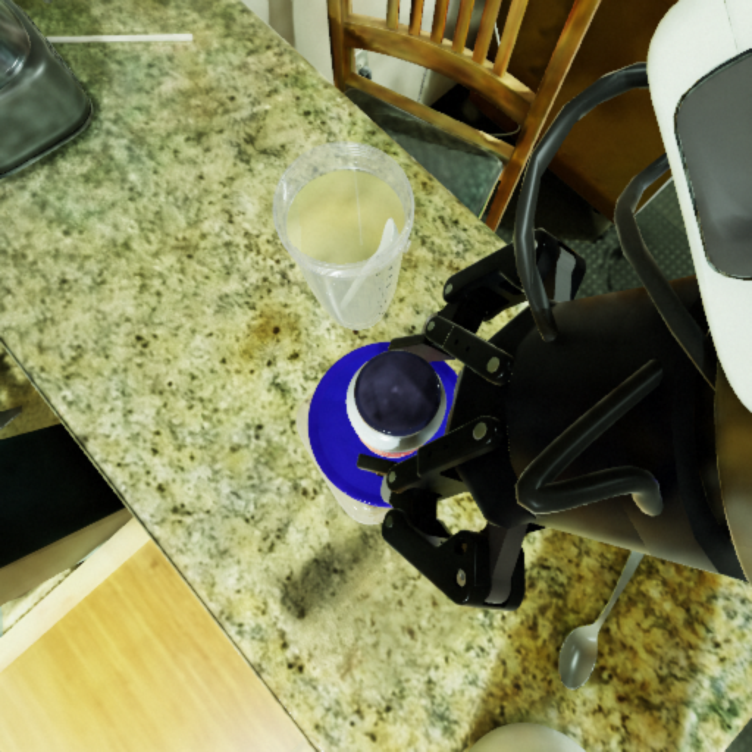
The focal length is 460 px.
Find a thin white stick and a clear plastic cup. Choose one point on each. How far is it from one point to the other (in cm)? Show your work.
Thin white stick: at (121, 38), depth ≈ 58.8 cm
Clear plastic cup: at (357, 201), depth ≈ 40.2 cm
Offset in the image plane ≈ 42.1 cm
Depth offset = 58.8 - 40.2 = 18.6 cm
Straight-line distance = √(offset in the image plane² + depth offset²) = √(42.1² + 18.6²) = 46.0 cm
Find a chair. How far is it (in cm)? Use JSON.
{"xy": [404, 118], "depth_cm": 95.5}
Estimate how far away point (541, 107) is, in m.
0.819
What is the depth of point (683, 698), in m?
0.422
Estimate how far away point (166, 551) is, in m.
0.457
